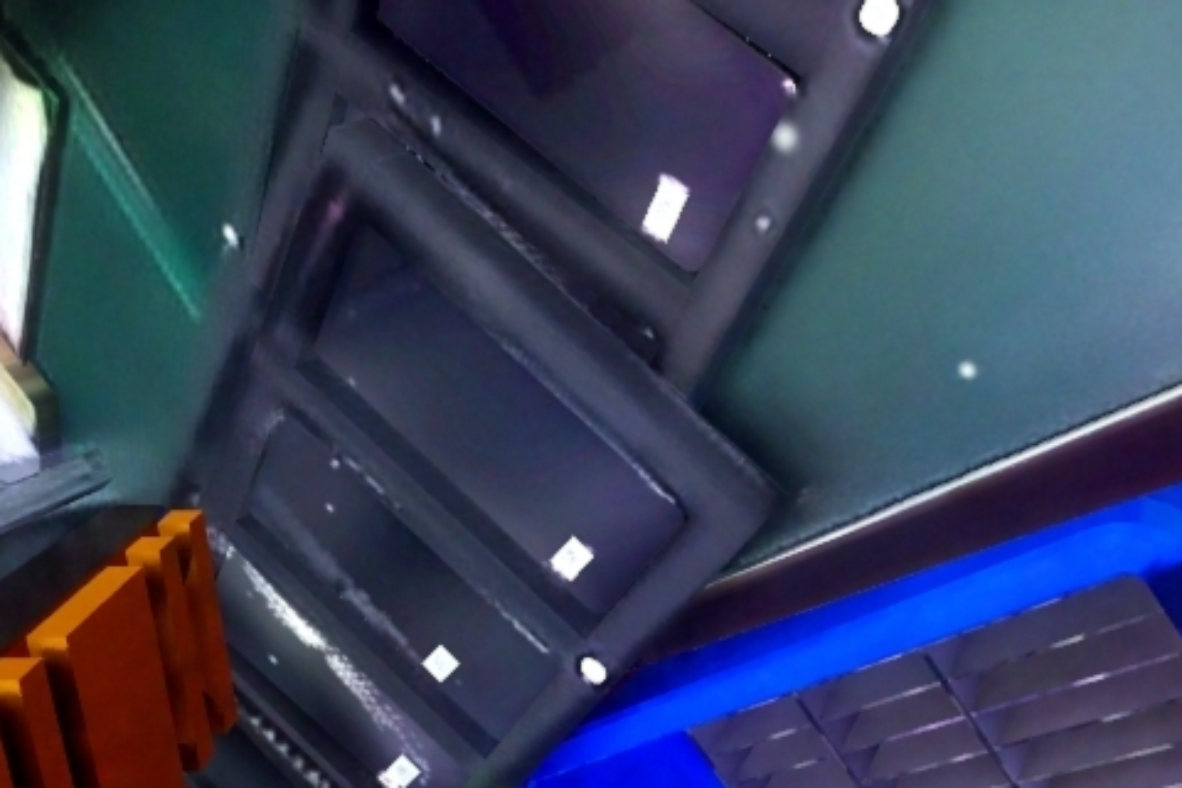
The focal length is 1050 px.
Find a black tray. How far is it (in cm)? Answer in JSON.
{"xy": [710, 476], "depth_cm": 35.8}
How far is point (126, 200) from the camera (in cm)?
54.4
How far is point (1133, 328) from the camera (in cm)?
32.2
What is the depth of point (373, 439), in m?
0.433
